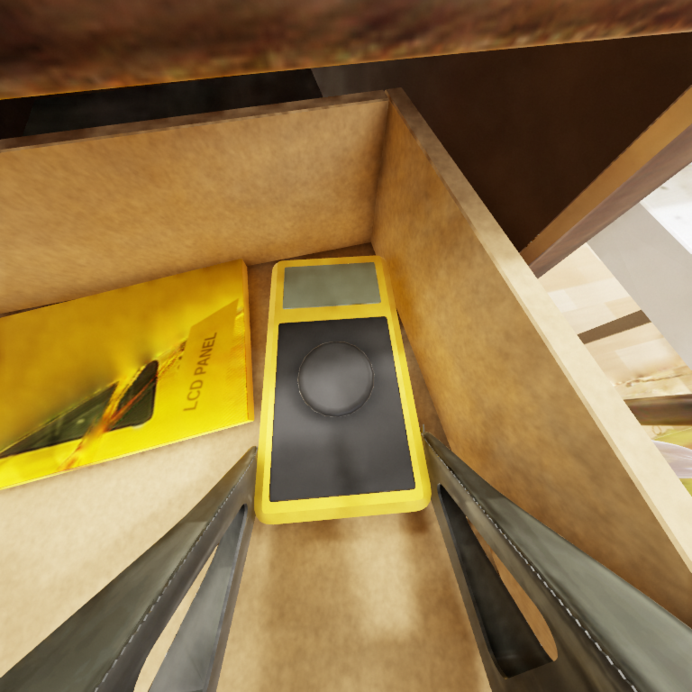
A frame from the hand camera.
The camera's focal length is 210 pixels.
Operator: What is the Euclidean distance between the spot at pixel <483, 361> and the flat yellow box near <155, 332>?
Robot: 18.0 cm
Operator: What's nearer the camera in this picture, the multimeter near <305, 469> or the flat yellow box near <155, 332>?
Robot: the multimeter
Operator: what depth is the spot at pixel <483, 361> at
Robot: 7.4 cm
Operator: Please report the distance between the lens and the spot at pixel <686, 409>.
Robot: 57.2 cm
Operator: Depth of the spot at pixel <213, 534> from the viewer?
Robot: 5.6 cm
